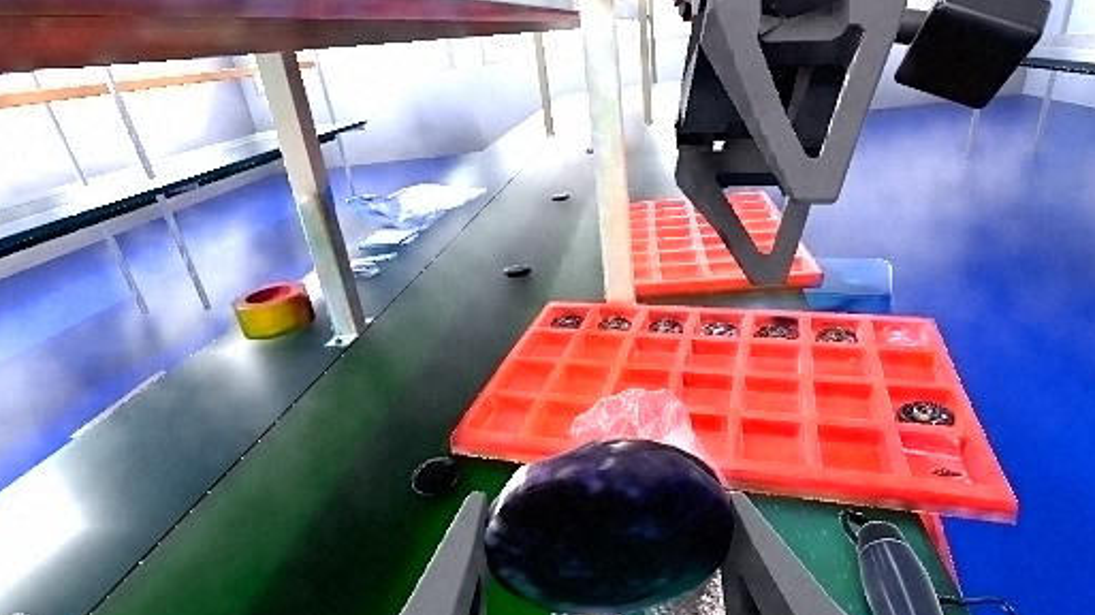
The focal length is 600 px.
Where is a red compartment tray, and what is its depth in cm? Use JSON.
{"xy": [790, 434], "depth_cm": 60.8}
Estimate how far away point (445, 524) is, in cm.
56.8
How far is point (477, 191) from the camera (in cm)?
187.3
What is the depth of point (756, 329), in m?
0.825
